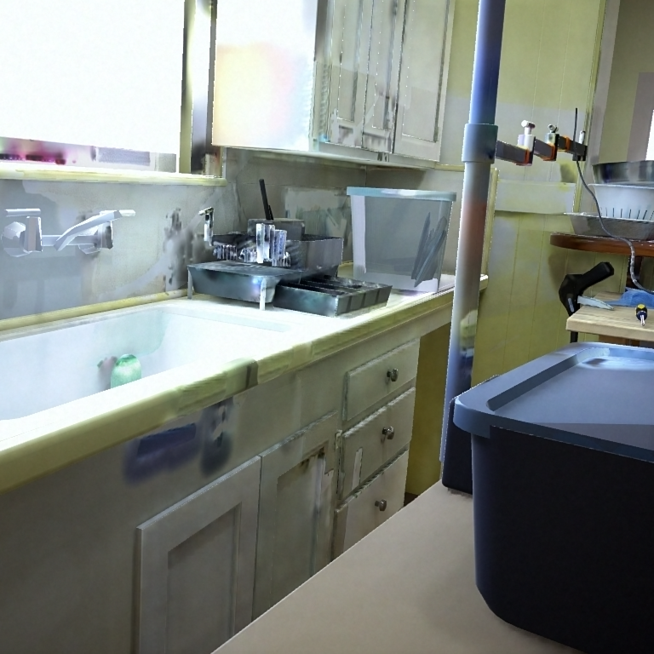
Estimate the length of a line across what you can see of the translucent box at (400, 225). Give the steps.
Physical size ≈ 25.6 cm
Endpoints: (397, 288), (402, 189)
Size in pixels = √((402 − 397)² + (288 − 189)²) = 99 px
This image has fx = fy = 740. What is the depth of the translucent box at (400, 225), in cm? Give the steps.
Distance from the camera = focal length × physical size ÷ size in pixels = 740 × 25.6 ÷ 99 = 191.4 cm
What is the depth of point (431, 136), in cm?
231.9
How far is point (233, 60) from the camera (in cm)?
164.5
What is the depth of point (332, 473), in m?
1.493
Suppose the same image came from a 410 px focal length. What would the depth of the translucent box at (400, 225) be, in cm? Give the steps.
Distance from the camera = focal length × physical size ÷ size in pixels = 410 × 25.6 ÷ 99 = 106.0 cm
